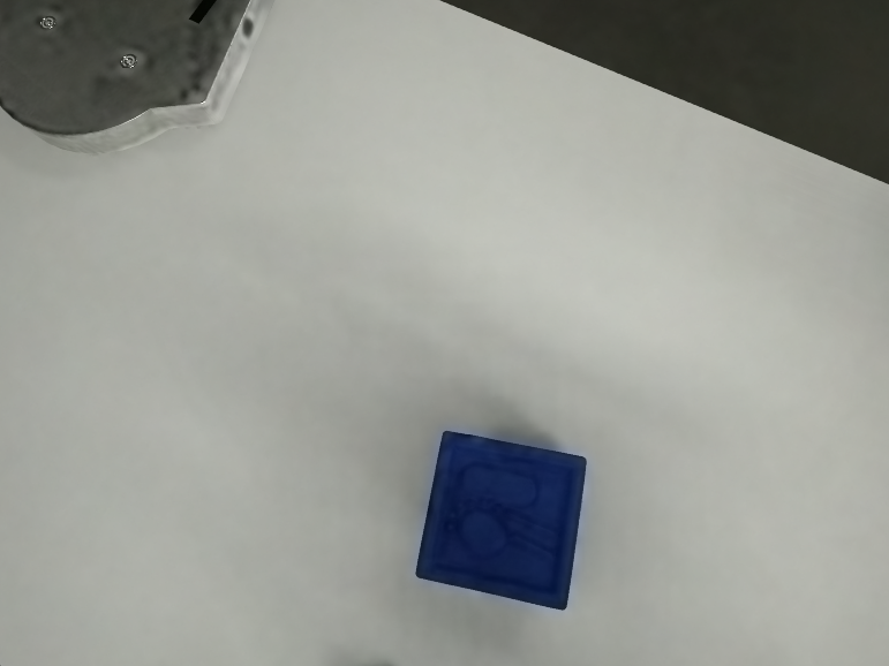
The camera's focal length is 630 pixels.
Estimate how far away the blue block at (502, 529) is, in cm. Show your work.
Actual span ~ 5.3 cm
Edges: (490, 594), (519, 444)
Span in the image = sqrt((519 - 490)**2 + (594 - 444)**2) = 153 px
Depth = focal length * actual span / span in the image = 630 * 5.3 / 153 = 21.8 cm
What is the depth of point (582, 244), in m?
0.36
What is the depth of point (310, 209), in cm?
38.3
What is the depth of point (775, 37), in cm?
123.0
